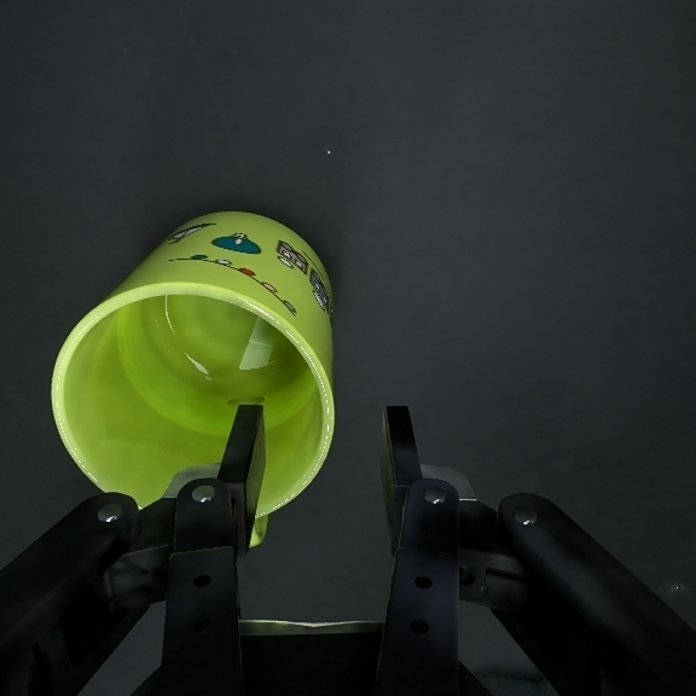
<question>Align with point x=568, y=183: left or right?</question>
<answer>right</answer>
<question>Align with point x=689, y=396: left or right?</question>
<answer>right</answer>
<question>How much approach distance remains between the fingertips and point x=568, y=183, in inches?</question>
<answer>4</answer>
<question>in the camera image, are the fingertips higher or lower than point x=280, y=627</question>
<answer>higher</answer>
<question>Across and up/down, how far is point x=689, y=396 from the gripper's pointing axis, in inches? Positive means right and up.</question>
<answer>(7, -2)</answer>
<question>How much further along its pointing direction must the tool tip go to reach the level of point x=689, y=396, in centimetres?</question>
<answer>10</answer>
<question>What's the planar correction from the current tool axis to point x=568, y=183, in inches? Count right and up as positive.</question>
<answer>(4, 2)</answer>
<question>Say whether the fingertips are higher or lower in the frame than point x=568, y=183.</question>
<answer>lower</answer>
